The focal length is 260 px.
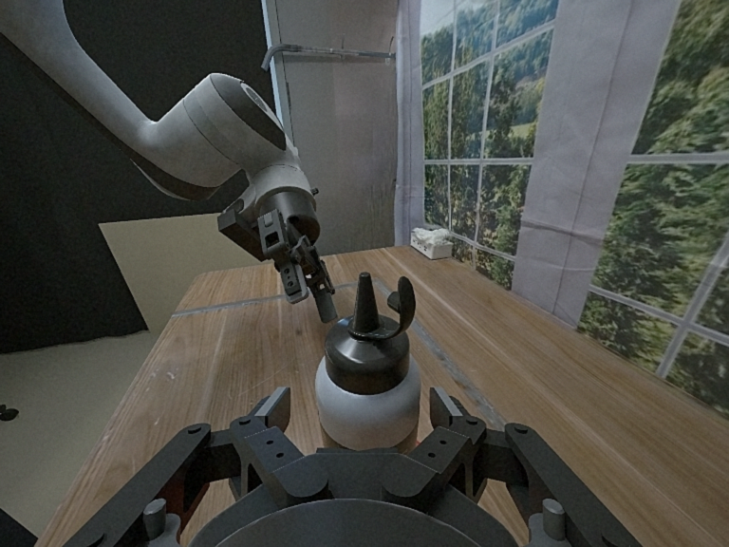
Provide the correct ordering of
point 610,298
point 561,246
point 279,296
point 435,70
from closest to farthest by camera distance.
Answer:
point 610,298
point 561,246
point 279,296
point 435,70

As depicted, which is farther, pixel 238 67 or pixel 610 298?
pixel 238 67

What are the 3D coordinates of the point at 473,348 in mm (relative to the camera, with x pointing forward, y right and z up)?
(439, 184, -126)

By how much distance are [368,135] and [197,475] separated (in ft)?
6.659

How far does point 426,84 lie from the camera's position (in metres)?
0.729

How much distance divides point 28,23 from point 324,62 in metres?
1.740

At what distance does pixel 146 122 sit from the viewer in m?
0.323

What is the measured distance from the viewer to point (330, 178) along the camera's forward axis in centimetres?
188.0

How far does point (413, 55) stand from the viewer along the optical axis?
72.9 centimetres

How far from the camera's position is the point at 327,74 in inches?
63.81

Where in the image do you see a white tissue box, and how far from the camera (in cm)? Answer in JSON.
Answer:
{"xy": [429, 253], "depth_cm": 77.9}

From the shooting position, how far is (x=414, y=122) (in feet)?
2.647

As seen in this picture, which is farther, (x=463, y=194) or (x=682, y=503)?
(x=463, y=194)

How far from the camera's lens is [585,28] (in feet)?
1.240

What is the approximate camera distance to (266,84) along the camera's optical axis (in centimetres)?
151.3

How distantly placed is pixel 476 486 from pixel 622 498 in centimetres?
28.3

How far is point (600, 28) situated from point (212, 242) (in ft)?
6.377

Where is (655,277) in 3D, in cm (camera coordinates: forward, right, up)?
(36.1, 40.5, -0.6)
